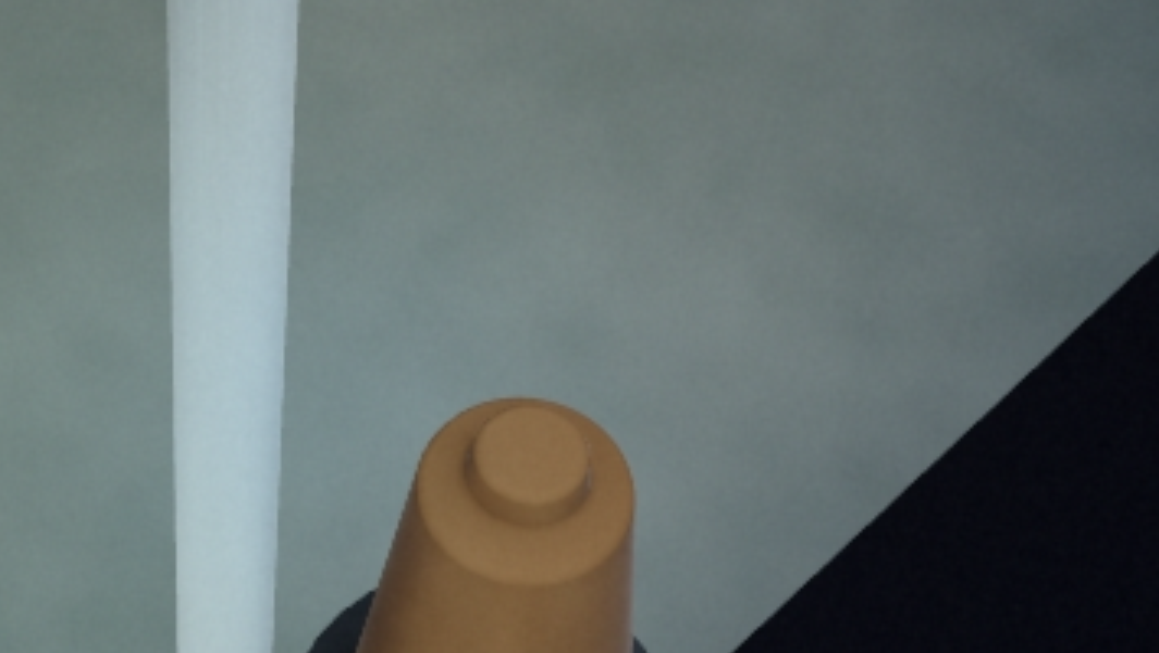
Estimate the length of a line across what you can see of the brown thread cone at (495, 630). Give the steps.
Physical size ≈ 5.5 cm
Endpoints: (366, 626), (632, 636)
Size in pixels = √((632 - 366)² + (636 - 626)²) = 266 px
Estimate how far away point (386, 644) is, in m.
0.595
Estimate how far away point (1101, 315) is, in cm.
190.1
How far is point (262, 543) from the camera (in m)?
0.459
